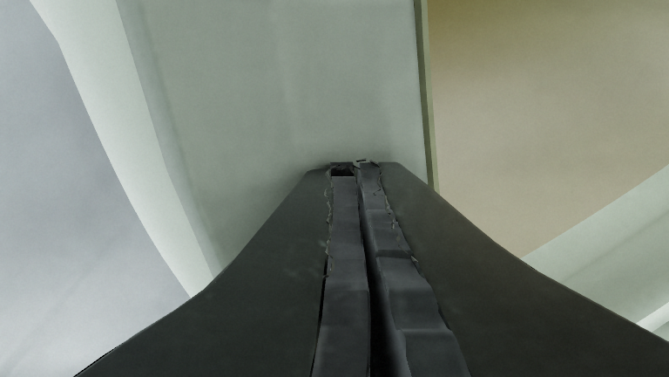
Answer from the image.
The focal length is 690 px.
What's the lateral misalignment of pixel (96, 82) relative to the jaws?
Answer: Left 3.6 cm.
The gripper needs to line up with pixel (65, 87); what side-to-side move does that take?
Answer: Left 18.3 cm.
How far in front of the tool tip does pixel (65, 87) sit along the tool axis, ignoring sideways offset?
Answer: About 34.7 cm.
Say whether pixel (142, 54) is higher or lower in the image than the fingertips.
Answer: Higher.
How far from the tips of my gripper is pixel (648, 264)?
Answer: About 13.5 cm.
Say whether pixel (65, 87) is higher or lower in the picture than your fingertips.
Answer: Higher.
